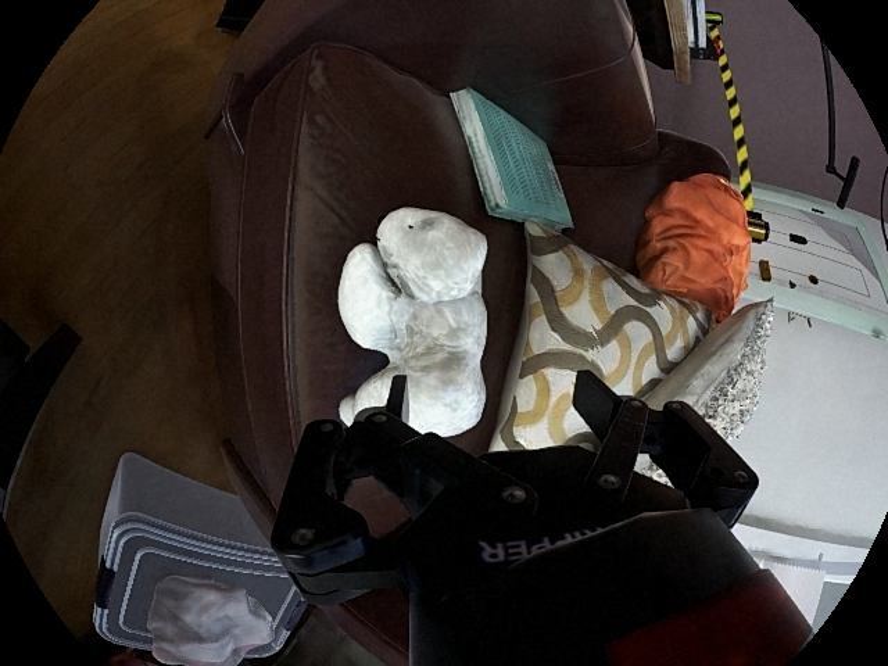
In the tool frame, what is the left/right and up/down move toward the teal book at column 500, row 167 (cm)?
right by 4.0 cm, up by 14.5 cm
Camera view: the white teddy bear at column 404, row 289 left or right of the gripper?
left
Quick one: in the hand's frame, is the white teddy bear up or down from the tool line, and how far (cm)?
up by 4.0 cm
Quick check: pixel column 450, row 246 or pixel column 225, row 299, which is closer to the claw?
pixel column 450, row 246
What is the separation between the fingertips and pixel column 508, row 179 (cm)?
about 23.5 cm
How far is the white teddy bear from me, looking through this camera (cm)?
about 20.6 cm
